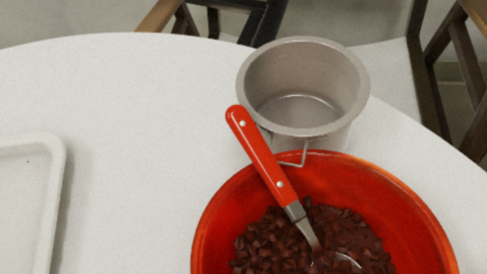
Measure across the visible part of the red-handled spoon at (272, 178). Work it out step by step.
Physical size ≈ 13.2 cm
Opposite edges: (225, 112), (332, 262)
Size in the image = √((332 - 225)² + (262 - 112)²) = 184 px
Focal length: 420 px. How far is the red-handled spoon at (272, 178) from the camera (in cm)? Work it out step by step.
Distance from the camera = focal length × physical size / size in the image = 420 × 13.2 / 184 = 30.1 cm
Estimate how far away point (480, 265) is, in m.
0.30
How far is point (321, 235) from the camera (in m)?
0.31
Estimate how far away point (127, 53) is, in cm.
47.4
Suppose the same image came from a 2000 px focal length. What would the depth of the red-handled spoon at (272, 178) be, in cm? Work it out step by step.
Distance from the camera = focal length × physical size / size in the image = 2000 × 13.2 / 184 = 143.5 cm
